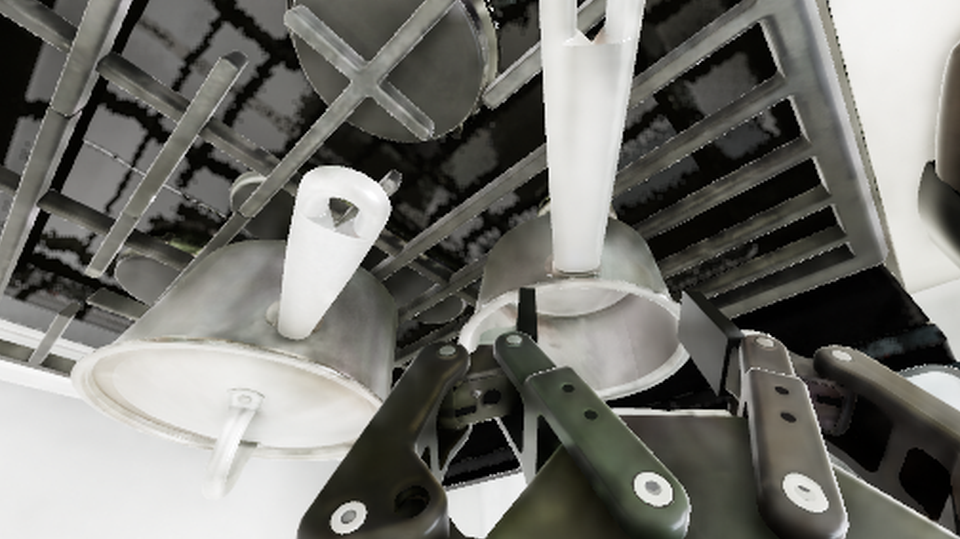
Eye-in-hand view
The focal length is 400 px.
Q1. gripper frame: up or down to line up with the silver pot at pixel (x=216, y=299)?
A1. Down

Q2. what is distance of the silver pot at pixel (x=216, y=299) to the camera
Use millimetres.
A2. Around 240 mm

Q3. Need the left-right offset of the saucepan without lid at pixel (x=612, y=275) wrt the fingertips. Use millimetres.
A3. 15 mm to the right

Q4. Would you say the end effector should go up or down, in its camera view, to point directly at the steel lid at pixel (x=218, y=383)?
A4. Down

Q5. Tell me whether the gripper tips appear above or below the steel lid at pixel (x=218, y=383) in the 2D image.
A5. Above

